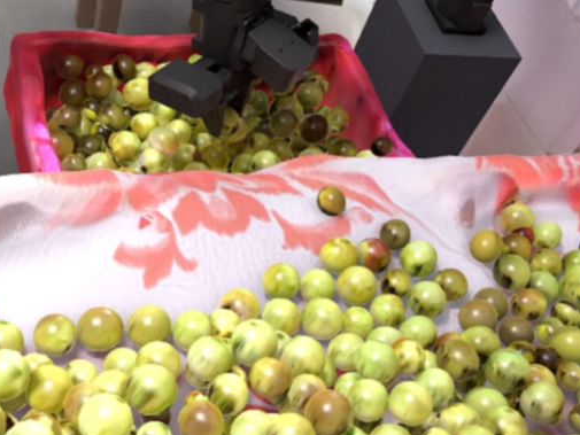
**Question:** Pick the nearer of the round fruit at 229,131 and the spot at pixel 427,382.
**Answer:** the spot at pixel 427,382

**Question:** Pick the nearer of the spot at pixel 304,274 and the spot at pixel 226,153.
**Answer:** the spot at pixel 304,274

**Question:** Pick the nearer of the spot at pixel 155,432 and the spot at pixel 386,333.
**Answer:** the spot at pixel 155,432

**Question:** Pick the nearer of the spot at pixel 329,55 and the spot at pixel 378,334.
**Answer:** the spot at pixel 378,334

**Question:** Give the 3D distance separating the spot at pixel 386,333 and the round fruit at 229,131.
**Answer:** about 29.7cm

